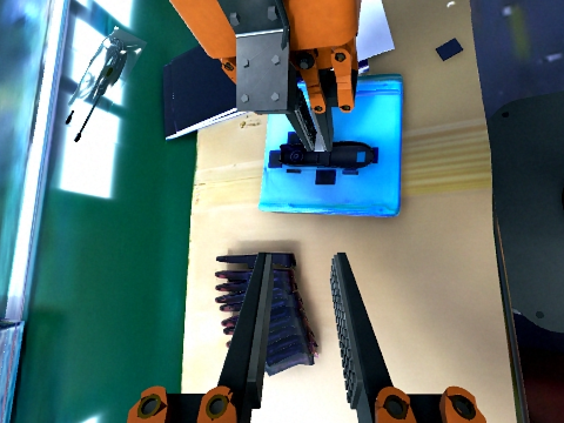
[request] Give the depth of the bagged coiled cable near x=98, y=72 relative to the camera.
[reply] Maybe 0.494 m.
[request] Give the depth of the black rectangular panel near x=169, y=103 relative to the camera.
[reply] Maybe 0.418 m.
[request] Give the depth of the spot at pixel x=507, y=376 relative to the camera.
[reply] Maybe 0.204 m.
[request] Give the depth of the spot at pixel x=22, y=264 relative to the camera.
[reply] Maybe 0.528 m.
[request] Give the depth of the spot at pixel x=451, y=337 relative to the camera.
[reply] Maybe 0.224 m.
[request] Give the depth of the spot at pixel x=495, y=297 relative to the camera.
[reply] Maybe 0.215 m.
